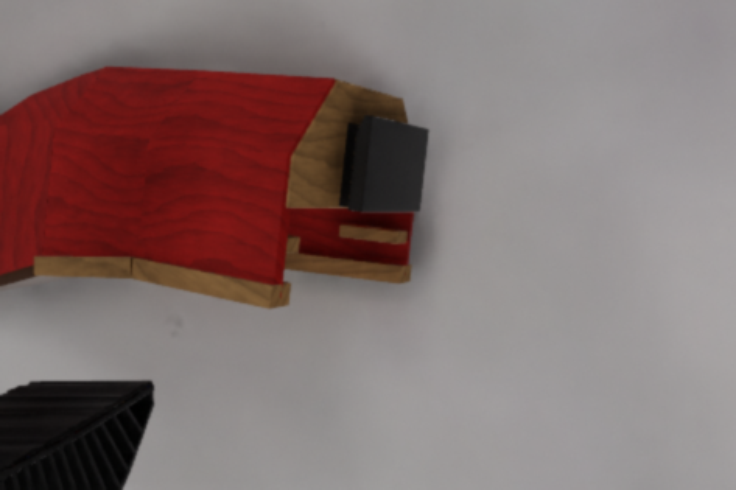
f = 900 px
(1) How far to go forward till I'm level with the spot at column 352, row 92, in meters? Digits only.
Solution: 0.044
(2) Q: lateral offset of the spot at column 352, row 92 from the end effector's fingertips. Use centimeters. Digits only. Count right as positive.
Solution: 4.1
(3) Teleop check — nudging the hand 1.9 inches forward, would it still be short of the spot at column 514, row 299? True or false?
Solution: True
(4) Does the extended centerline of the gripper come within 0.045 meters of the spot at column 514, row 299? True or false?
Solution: False
